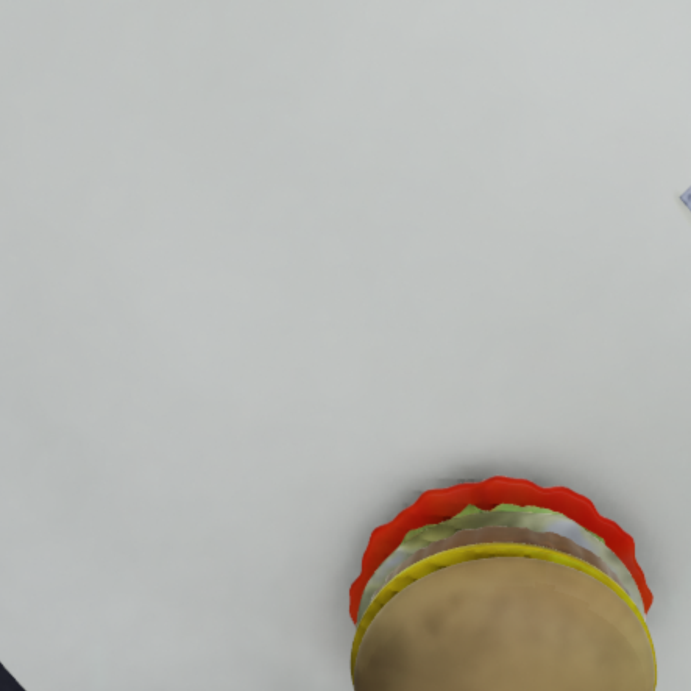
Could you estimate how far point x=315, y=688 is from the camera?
The camera is 20 centimeters from point x=315, y=688.
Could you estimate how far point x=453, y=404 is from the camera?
The camera is 18 centimeters from point x=453, y=404.
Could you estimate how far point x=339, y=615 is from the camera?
The camera is 19 centimeters from point x=339, y=615.
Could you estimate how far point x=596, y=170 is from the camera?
The camera is 16 centimeters from point x=596, y=170.
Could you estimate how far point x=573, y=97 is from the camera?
The camera is 16 centimeters from point x=573, y=97.
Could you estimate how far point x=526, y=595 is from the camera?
The camera is 12 centimeters from point x=526, y=595.
